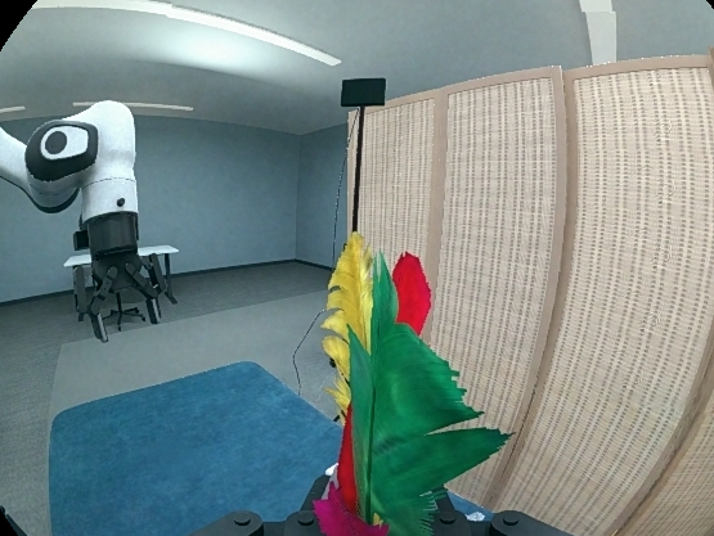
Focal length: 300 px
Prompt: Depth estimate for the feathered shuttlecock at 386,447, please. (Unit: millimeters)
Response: 69 mm

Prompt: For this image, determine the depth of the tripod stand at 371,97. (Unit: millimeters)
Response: 927 mm

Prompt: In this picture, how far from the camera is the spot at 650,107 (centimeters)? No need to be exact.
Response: 40 cm

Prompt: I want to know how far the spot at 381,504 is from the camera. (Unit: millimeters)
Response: 71 mm

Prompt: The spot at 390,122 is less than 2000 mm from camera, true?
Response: yes

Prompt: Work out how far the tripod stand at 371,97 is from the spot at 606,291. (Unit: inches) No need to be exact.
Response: 37 in

